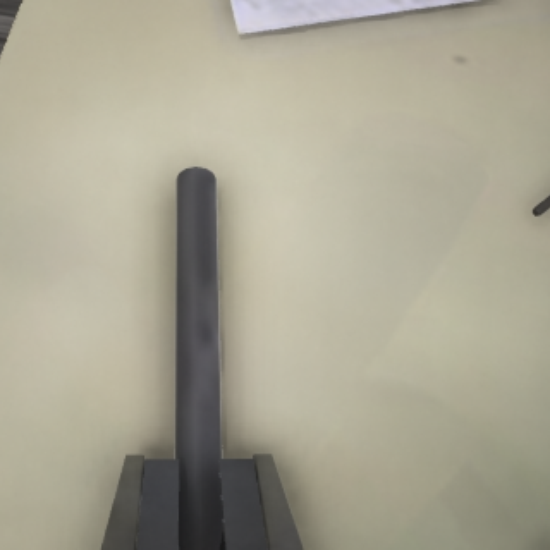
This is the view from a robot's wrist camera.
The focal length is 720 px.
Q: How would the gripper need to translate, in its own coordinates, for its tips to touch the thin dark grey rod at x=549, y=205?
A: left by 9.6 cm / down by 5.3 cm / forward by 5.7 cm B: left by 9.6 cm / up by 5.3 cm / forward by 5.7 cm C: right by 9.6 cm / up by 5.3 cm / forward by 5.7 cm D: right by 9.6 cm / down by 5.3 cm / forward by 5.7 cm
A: C
